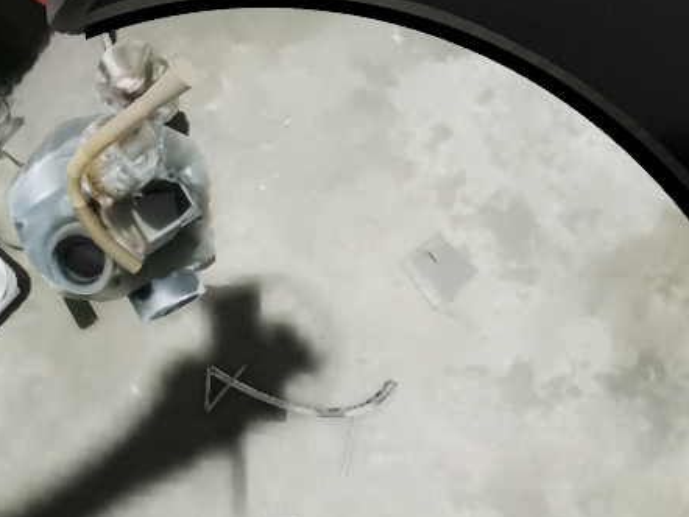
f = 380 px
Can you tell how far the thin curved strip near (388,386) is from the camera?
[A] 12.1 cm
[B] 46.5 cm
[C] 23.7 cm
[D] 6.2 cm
B
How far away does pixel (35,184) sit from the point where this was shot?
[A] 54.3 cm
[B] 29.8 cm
B
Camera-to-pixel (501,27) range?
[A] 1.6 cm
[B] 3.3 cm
A
